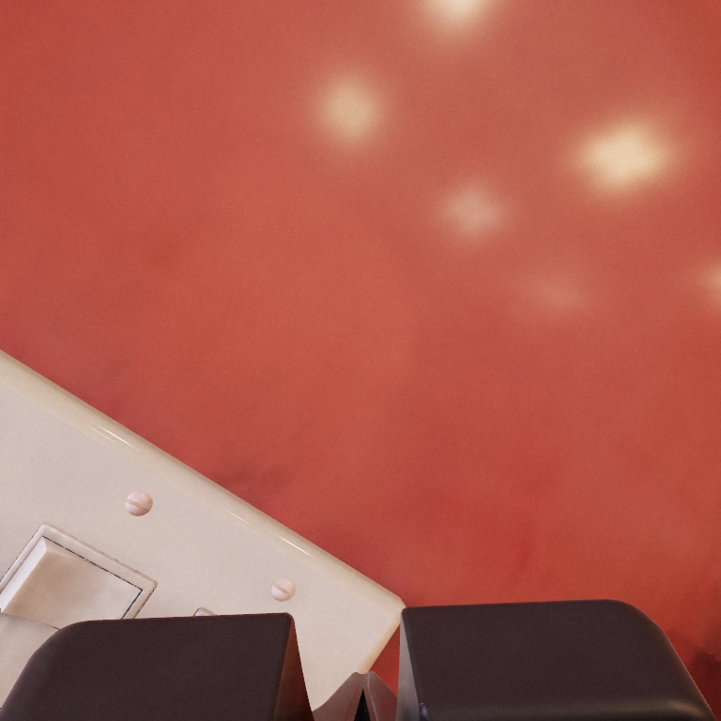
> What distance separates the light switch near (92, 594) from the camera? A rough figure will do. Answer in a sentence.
The depth is 16 cm.
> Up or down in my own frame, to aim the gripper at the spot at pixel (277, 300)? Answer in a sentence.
Go up.
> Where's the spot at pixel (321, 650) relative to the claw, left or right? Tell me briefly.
The spot at pixel (321, 650)? left.
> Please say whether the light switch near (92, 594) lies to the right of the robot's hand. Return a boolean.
false
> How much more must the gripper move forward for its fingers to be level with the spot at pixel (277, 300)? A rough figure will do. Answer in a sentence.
That'd be 6 cm.
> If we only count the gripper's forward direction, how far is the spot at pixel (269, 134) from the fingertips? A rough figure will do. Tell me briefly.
Still 8 cm.
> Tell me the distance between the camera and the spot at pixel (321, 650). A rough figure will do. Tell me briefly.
18 cm from the camera.
